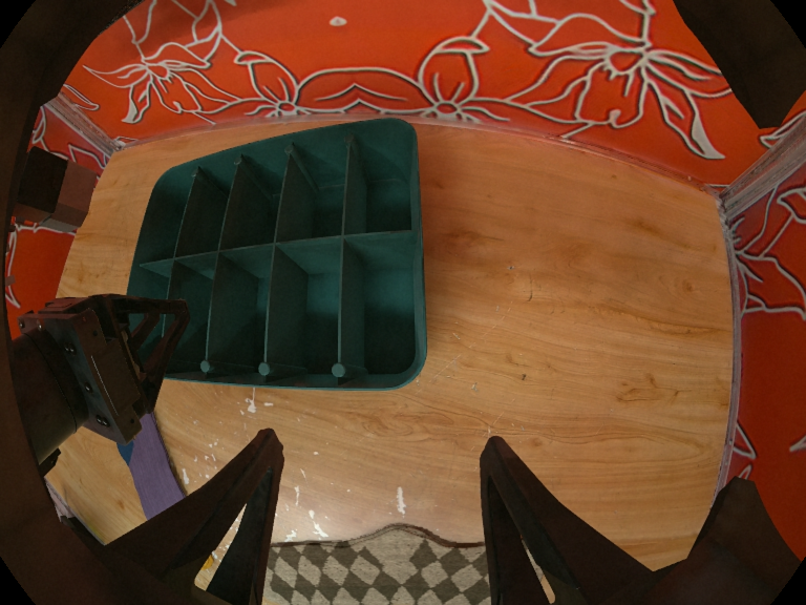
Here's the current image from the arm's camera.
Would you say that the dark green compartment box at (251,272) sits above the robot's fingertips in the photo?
Yes

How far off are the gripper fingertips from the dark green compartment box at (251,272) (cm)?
27.5cm

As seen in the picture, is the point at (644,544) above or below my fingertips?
Below

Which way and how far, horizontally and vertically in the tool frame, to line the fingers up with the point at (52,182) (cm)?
16.0cm left, 9.8cm up

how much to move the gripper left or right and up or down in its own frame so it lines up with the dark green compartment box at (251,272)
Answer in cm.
14.8cm left, 3.6cm down

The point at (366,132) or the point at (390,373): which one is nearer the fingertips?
The point at (390,373)

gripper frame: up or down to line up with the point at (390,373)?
Down

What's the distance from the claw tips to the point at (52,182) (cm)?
19.2cm

